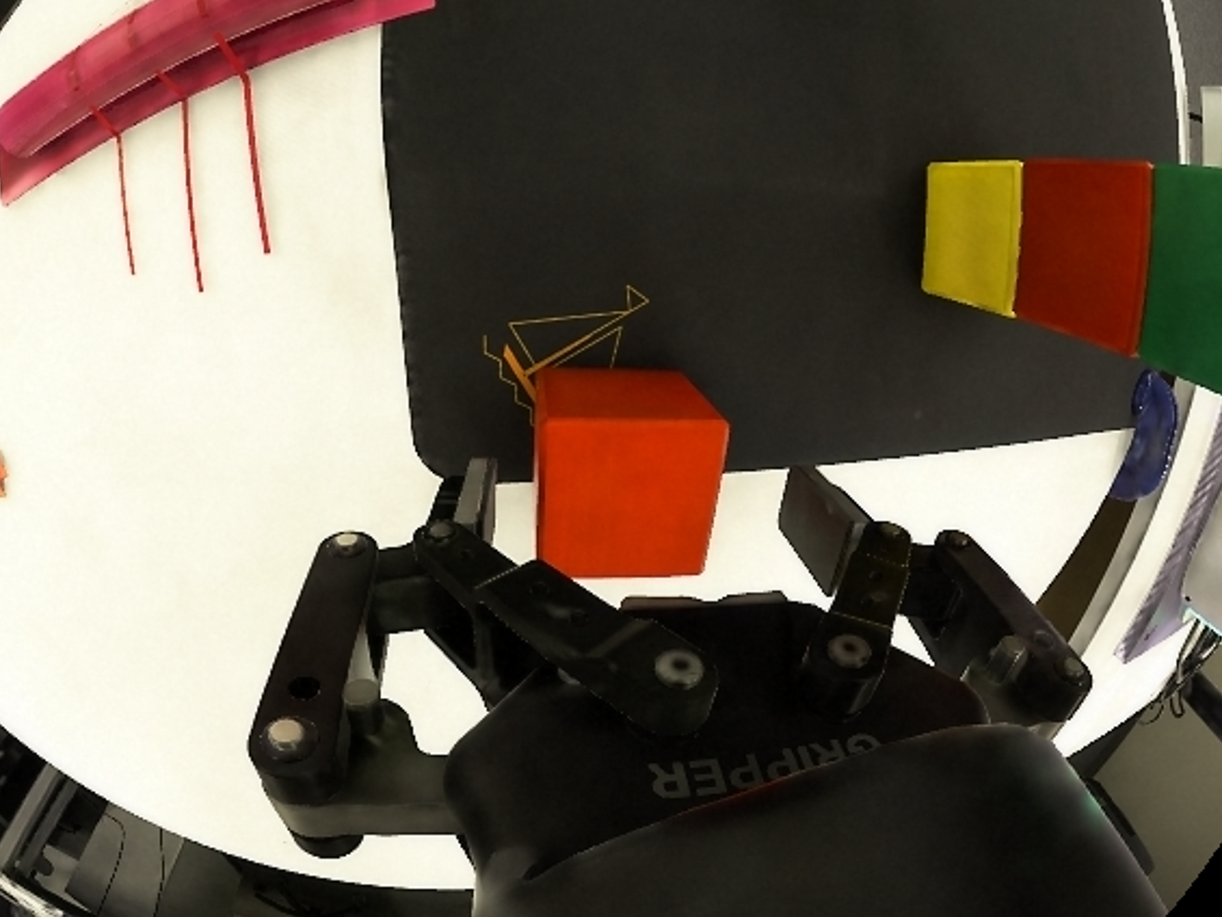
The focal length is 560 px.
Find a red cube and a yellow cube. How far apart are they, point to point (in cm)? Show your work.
Red cube: at (632, 513), depth ≈ 14.6 cm
Yellow cube: at (961, 251), depth ≈ 15.0 cm
Gap in the image plane ≈ 14.4 cm
Depth gap = 15.0 - 14.6 = 0.4 cm
Straight-line distance = √(gap in the image plane² + depth gap²) = √(14.4² + 0.4²) = 14.4 cm
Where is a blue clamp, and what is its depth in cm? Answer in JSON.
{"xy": [1136, 463], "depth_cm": 20.8}
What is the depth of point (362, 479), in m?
0.199
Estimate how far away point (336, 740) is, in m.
0.058
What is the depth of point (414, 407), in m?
0.188
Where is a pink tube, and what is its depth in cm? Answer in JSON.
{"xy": [204, 35], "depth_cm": 12.7}
